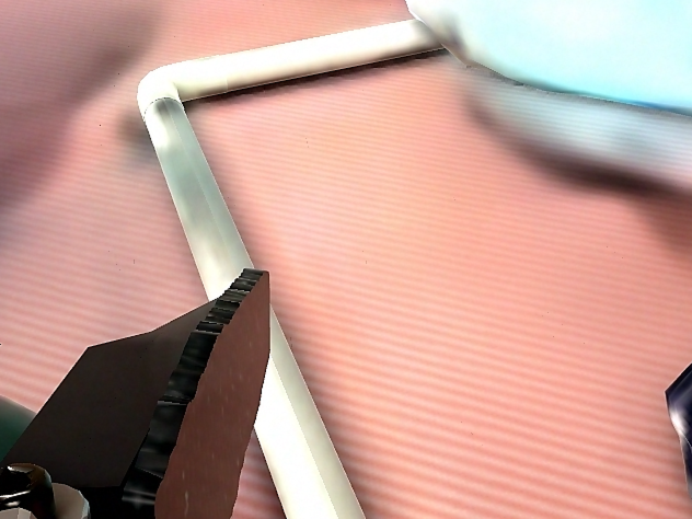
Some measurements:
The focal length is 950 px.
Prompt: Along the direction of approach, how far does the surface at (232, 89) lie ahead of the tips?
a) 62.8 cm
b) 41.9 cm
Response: b

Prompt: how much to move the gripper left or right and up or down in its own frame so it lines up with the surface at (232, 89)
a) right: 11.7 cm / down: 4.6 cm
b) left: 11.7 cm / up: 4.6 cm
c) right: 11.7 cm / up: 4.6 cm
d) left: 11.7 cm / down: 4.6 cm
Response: d

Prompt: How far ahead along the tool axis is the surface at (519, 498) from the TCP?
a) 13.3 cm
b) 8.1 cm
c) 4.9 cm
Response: a

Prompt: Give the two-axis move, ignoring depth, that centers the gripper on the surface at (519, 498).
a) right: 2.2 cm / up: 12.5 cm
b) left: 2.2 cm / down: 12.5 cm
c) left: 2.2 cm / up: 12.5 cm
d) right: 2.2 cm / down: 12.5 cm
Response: d

